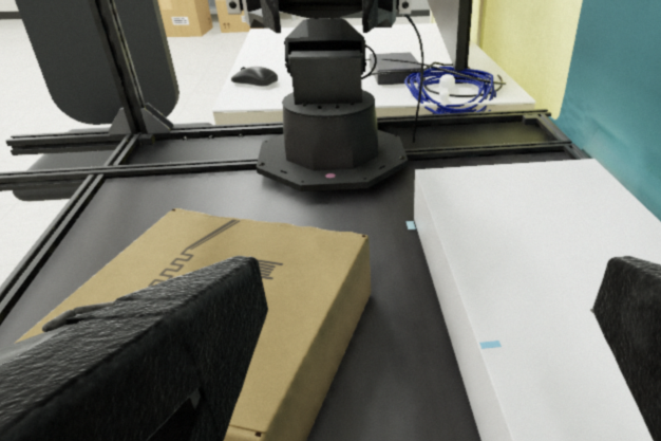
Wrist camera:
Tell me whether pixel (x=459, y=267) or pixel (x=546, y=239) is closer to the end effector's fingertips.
pixel (x=459, y=267)
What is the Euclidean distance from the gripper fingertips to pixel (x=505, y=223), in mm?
403
